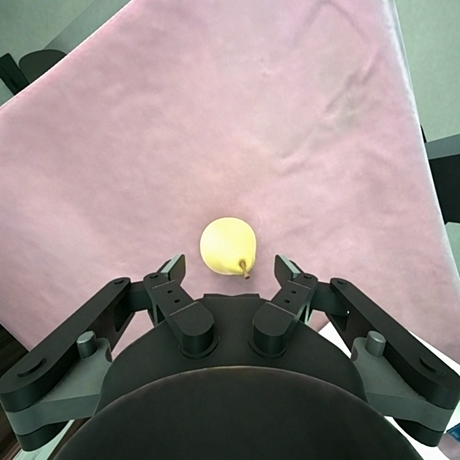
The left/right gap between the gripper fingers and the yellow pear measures 3 millimetres to the right.
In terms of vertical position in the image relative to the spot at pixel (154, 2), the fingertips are further down.
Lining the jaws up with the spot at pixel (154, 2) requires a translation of 86 millimetres to the left and 280 millimetres up.
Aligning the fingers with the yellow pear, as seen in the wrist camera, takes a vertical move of 23 millimetres up.
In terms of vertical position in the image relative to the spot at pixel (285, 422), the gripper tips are further up.
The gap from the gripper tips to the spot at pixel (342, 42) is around 296 millimetres.
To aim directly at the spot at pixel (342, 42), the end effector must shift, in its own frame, up.
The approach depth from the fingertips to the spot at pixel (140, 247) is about 88 millimetres.
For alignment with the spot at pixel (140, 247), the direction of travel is left.
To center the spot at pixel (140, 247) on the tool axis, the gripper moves 140 millimetres to the left and 15 millimetres down.
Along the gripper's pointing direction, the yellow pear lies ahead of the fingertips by 16 millimetres.
